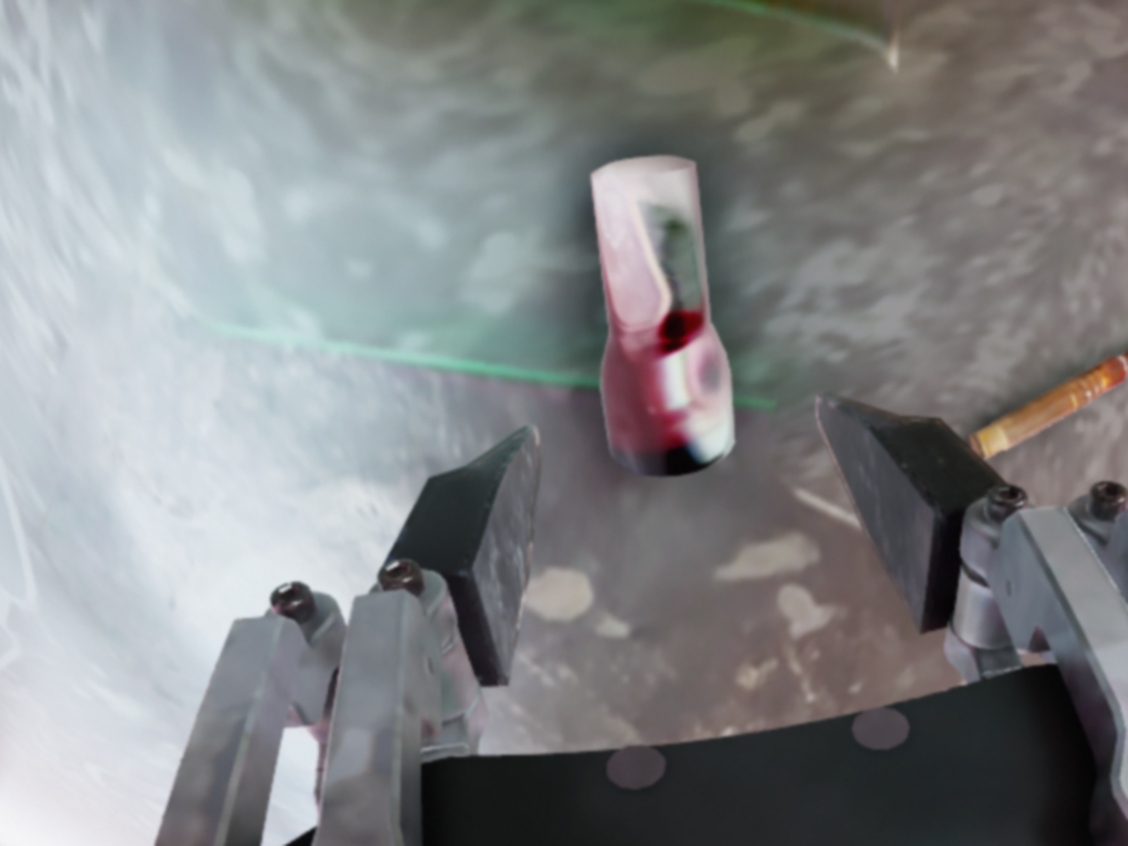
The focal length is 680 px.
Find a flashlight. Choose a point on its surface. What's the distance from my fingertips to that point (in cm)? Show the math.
Where the fingertips would meet: pixel (678, 420), depth ≈ 13.8 cm
Flashlight: pixel (676, 405), depth ≈ 16.7 cm
Ahead = object depth − fingertip depth = 16.7 − 13.8 = 2.9 cm
Right of the fingertips ≈ 0.1 cm
Down from the fingertips ≈ 0.0 cm
Straight-line distance = √(ahead² + right² + down²) = √(2.9² + 0.1² + 0.0²) = 2.9 cm
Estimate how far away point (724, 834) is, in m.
0.038
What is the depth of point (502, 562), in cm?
9.1
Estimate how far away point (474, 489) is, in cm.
9.6
